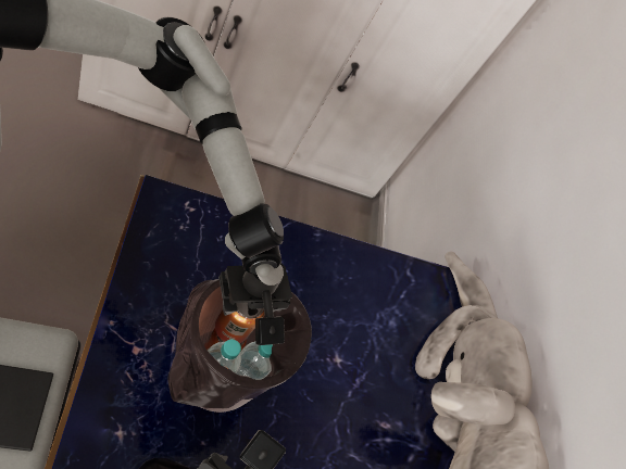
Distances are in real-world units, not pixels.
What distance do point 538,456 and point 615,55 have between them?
0.904 meters

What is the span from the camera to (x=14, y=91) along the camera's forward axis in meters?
2.343

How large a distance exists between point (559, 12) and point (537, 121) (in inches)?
12.70

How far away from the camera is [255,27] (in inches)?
80.24

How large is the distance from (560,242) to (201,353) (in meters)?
0.860

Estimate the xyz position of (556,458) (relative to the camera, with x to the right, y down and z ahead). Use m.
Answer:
(0.483, 0.444, 1.264)

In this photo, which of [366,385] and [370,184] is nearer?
[366,385]

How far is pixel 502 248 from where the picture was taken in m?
1.685

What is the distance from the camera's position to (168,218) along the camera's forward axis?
4.683 ft

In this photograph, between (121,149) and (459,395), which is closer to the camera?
(459,395)

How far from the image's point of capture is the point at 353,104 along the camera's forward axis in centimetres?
226.6

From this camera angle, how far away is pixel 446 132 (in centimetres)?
226.5

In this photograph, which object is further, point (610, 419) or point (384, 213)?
point (384, 213)

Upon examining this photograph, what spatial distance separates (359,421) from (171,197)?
2.075 feet

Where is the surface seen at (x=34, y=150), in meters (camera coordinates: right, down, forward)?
(-0.938, -0.284, 2.260)

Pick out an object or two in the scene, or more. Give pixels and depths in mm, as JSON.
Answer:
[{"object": "grey plush rabbit toy", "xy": [502, 370], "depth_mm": 1321}, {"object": "white cabinet", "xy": [411, 62], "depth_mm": 2075}]

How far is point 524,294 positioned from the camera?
1530 mm

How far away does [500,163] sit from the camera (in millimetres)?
1826
